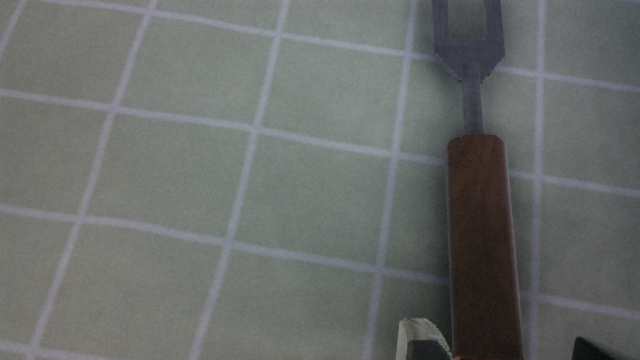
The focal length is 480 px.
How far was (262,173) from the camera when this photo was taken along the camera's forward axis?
15.4 centimetres

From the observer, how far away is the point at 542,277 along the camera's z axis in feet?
0.475

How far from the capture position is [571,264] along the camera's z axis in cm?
14.6

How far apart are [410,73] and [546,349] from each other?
0.319 ft

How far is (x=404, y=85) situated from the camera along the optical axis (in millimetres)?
165

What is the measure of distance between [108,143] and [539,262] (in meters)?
0.142

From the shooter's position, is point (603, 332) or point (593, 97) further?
point (593, 97)

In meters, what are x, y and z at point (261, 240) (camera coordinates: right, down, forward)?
(-0.018, 0.019, 0.147)

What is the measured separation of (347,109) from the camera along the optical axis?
0.162 m

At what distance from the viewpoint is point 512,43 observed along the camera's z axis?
172 mm

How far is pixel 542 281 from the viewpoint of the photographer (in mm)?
145

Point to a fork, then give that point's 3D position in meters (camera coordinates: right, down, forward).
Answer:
[471, 218], at (0.042, 0.011, 0.133)

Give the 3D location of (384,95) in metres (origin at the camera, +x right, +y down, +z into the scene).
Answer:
(0.022, -0.029, 0.164)

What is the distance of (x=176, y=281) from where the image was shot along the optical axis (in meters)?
0.142

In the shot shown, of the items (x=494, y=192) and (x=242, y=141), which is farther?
(x=242, y=141)

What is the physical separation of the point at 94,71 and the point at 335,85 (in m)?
0.083

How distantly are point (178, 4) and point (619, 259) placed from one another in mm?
172
